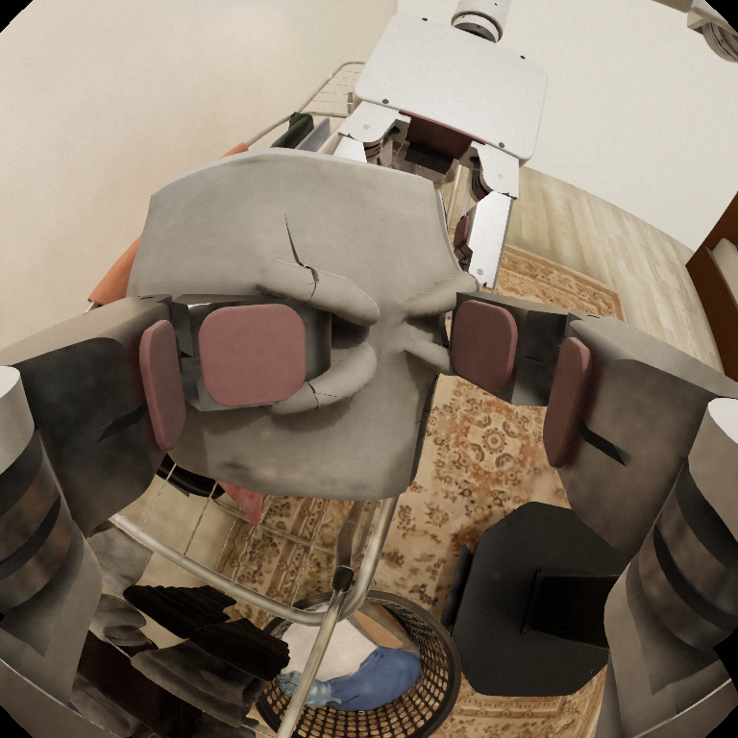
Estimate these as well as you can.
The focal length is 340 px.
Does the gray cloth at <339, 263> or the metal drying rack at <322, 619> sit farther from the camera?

metal drying rack

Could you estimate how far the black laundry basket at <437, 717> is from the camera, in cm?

46.4

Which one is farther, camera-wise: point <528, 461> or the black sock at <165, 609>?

point <528, 461>

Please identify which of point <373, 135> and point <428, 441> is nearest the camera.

point <373, 135>

